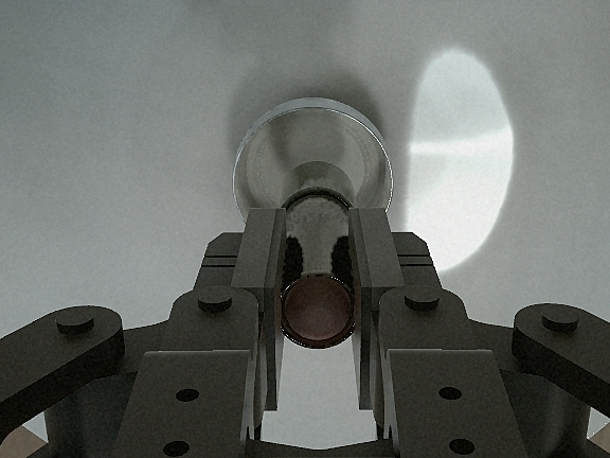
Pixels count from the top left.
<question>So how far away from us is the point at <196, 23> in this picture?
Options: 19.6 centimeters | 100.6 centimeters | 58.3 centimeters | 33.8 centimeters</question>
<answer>19.6 centimeters</answer>
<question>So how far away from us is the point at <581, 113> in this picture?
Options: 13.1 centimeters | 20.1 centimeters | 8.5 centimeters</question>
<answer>20.1 centimeters</answer>
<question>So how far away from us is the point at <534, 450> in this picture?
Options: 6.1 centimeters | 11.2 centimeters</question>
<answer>11.2 centimeters</answer>
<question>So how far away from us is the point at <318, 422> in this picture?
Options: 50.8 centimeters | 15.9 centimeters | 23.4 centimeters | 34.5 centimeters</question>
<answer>23.4 centimeters</answer>
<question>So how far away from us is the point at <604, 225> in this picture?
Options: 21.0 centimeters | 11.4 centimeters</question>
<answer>21.0 centimeters</answer>
